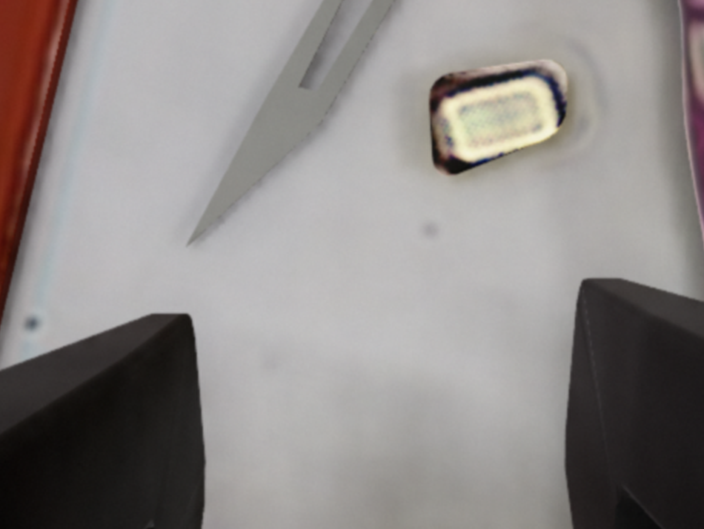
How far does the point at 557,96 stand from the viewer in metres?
0.10

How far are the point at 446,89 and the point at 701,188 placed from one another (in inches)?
0.97

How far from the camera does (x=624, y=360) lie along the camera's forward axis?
2.18 inches

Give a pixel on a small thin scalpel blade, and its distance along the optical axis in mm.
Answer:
(291, 119), 103 mm

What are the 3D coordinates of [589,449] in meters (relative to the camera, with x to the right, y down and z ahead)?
(0.014, 0.011, 0.065)

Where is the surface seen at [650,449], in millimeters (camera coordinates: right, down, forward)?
(14, 9, 51)

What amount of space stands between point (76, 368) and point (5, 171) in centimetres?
5.9

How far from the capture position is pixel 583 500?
0.07 metres

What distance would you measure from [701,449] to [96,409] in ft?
0.09

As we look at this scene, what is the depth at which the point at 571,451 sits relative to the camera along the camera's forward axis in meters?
0.07

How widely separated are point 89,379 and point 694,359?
26 millimetres

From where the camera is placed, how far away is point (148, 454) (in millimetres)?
58

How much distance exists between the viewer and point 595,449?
0.208 feet

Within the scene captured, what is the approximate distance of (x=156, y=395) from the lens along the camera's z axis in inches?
2.34

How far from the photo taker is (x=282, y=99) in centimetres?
10.3
